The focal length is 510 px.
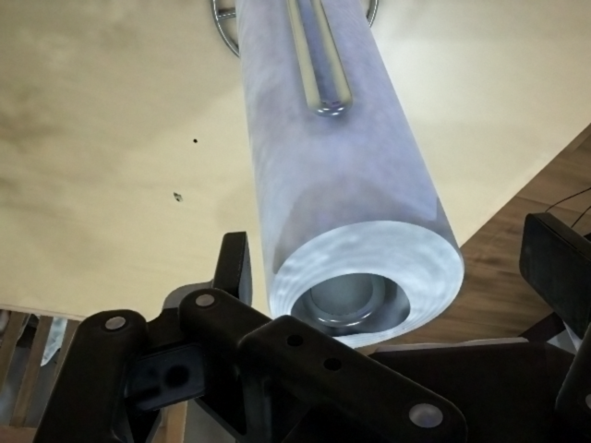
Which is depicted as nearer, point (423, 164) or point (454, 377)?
point (454, 377)

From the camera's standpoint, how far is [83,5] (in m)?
0.377

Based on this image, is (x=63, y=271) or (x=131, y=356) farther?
(x=63, y=271)

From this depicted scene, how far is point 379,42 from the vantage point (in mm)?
419

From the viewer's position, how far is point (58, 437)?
79 mm

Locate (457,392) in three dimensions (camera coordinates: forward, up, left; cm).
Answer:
(8.6, -2.9, -2.7)

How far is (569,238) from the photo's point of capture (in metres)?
0.137

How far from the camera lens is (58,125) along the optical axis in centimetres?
45.2

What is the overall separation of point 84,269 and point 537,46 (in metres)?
0.529

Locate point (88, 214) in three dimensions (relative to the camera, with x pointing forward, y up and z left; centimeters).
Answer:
(53.6, 0.7, 21.8)

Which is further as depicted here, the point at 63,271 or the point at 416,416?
the point at 63,271

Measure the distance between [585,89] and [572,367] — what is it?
1.551ft

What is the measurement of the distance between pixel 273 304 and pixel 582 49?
1.334 ft

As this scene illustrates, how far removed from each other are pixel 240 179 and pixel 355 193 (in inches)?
14.45

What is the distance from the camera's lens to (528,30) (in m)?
0.423

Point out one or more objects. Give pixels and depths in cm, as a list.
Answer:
- dining chair (38, 349): 86.5 cm
- paper towel holder (337, 73): 19.0 cm

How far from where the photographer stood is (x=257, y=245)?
596 millimetres

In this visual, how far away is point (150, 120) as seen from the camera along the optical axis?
45.6 centimetres
